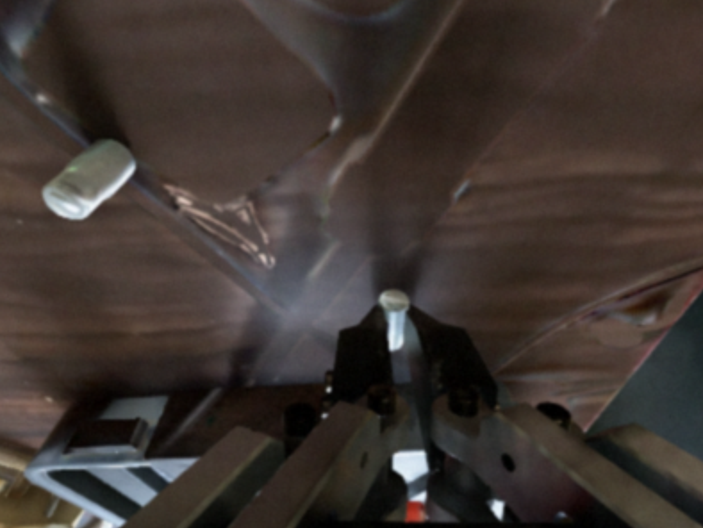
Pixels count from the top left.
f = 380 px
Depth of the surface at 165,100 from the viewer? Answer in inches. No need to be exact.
Roughly 3 in from the viewpoint.
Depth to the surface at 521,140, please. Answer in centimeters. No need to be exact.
Approximately 9 cm.
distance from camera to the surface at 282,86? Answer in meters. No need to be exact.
0.09 m from the camera.
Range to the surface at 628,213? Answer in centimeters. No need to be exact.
Depth: 10 cm.
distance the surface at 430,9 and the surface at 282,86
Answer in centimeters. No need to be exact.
They're about 3 cm apart.
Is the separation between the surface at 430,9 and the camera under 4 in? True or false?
True.
